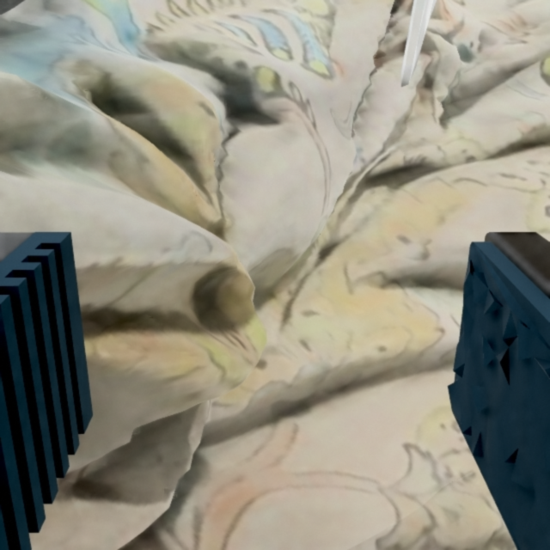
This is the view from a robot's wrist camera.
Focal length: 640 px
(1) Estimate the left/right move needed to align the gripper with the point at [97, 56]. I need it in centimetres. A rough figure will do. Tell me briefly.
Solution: 6 cm to the left to line up with the point at [97, 56].
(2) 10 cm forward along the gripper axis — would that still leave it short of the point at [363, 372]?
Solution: Yes
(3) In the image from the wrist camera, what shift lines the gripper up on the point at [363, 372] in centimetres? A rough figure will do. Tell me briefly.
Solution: 4 cm to the right and 10 cm down, then it's aligned.
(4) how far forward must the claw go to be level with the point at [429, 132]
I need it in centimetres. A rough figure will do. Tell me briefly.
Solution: The point at [429, 132]: 30 cm.
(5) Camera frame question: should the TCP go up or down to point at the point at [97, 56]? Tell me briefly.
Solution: The answer is up.
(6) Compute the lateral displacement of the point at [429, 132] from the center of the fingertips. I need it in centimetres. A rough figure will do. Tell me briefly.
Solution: It's 9 cm to the right.
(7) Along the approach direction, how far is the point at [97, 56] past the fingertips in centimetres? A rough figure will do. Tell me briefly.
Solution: 18 cm more.
